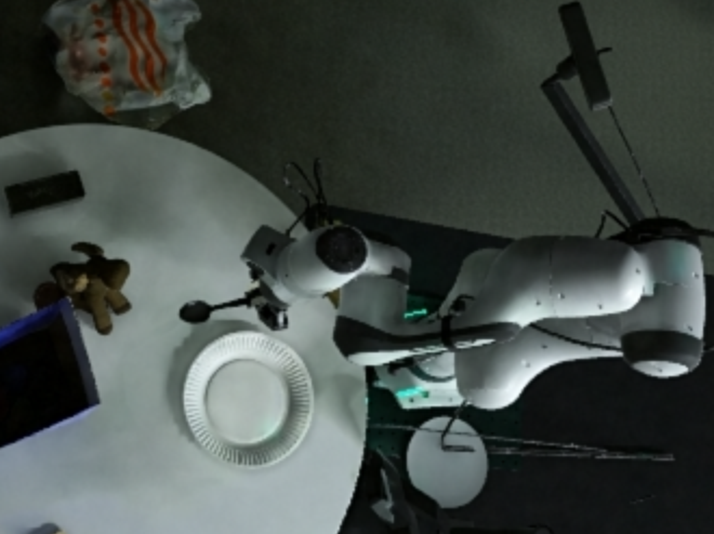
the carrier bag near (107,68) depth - 288cm
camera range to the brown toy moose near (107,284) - 164cm
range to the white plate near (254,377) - 186cm
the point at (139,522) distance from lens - 175cm
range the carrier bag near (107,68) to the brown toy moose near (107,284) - 140cm
